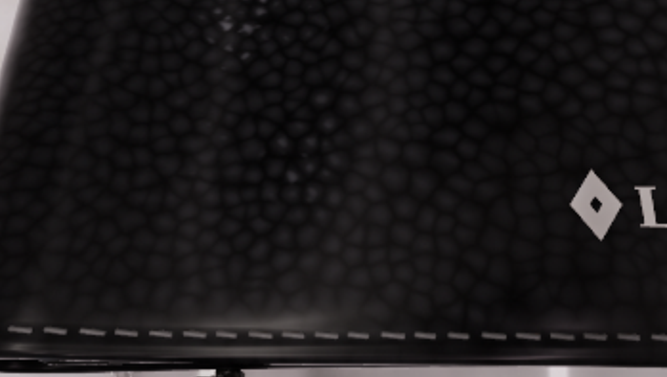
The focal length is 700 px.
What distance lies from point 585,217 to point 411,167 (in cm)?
1.8

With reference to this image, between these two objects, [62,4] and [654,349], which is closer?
[654,349]

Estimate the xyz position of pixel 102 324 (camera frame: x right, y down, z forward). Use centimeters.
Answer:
(-2.2, 1.3, 6.8)

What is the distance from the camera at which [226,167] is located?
7.6 cm

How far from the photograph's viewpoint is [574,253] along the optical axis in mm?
66

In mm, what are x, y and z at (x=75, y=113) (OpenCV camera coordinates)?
(-28, -8, 78)

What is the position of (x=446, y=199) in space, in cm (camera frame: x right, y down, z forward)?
(1.1, 0.1, 7.0)

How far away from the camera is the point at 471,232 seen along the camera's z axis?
0.07m

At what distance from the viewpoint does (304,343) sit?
0.217 feet

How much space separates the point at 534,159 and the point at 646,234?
1.3cm

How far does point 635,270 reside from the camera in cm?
6.5

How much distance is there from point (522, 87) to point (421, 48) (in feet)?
0.04

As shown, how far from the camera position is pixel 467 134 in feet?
0.24

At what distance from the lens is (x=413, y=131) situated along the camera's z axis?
0.240 ft

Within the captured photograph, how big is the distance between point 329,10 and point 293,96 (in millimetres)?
12

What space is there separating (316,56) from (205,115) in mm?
14

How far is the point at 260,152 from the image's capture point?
7.6 cm

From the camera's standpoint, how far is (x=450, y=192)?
0.07m

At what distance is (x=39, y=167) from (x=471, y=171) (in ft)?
0.15
